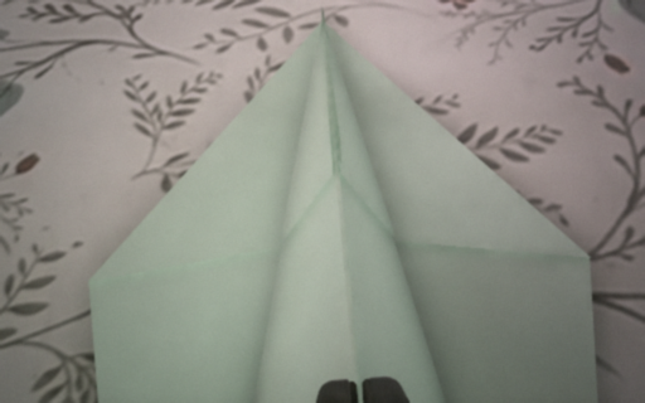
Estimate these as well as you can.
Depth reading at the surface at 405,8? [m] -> It's 0.247 m away.
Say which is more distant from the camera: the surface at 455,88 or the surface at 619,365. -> The farther one is the surface at 455,88.
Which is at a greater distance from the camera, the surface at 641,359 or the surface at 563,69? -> Farther: the surface at 563,69
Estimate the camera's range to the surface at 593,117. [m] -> 0.216 m.
